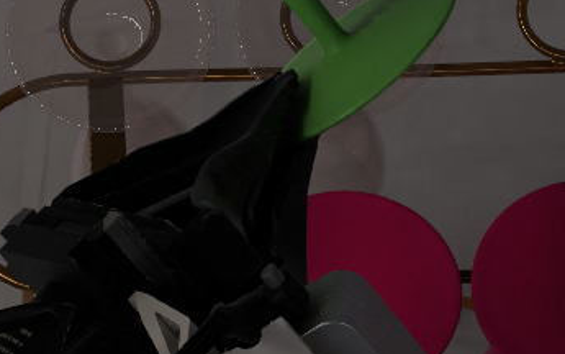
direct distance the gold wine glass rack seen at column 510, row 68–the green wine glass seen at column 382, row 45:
14.9 centimeters
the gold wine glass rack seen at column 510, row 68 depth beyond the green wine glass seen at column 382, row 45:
14.1 centimeters
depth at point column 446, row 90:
128.0 centimeters
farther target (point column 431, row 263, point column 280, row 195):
point column 431, row 263
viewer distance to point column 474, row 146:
127.0 centimeters
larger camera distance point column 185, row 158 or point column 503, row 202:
point column 503, row 202
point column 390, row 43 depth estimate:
78.1 centimeters
